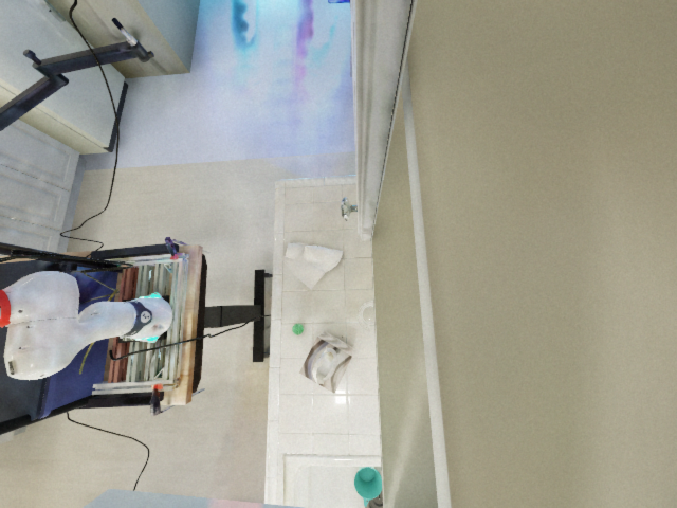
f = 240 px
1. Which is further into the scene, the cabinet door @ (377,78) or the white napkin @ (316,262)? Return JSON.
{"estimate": "white napkin"}
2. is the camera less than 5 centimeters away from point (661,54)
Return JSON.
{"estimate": false}
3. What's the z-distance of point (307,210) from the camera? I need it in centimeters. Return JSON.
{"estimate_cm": 91.7}
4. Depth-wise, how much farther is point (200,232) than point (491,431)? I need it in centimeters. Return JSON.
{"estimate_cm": 185.6}
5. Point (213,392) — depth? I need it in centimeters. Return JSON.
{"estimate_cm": 167.4}
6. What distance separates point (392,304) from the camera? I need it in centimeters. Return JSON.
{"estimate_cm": 34.0}
